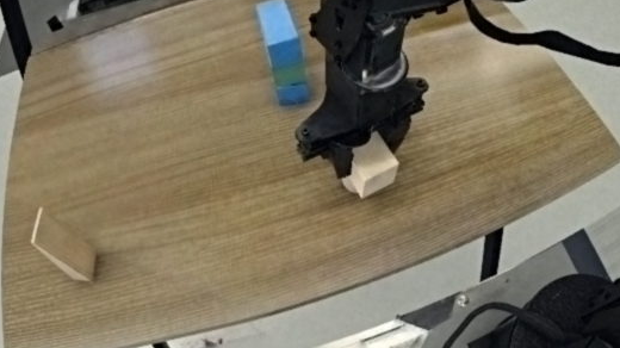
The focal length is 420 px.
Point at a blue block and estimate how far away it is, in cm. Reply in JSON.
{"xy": [293, 92], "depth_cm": 39.8}
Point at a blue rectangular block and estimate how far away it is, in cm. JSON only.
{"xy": [274, 23], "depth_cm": 35.5}
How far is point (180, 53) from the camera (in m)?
0.474
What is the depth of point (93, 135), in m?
0.411
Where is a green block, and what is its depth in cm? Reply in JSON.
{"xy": [289, 74], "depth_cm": 38.0}
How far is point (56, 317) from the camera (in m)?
0.295
